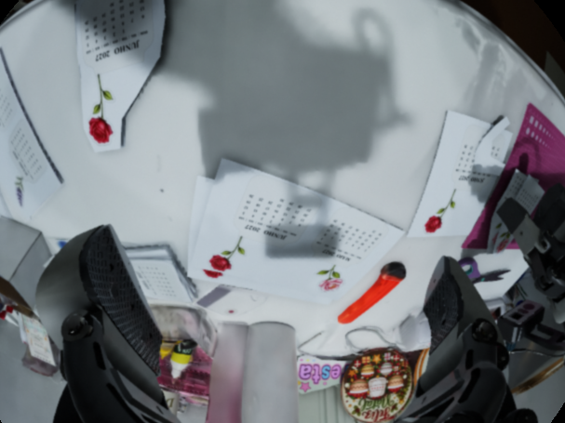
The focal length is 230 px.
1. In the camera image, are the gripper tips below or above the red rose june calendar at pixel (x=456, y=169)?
below
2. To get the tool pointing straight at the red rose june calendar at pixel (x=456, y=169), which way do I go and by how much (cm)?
18.1 centimetres right, 1.2 centimetres up
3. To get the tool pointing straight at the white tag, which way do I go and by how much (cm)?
5.9 centimetres left, 20.8 centimetres down
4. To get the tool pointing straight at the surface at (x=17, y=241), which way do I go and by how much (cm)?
40.4 centimetres left, 6.6 centimetres down
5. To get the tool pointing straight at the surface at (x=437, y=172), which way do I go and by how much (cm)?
15.7 centimetres right, 0.7 centimetres up
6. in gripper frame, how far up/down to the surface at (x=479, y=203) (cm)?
2.6 centimetres down
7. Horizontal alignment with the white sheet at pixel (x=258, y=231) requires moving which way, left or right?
left
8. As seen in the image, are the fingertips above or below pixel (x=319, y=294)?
above
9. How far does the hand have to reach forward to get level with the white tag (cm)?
about 14.8 centimetres
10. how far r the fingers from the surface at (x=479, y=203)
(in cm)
about 27.5 centimetres
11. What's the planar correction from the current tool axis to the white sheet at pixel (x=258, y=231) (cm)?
2.3 centimetres left, 6.9 centimetres down
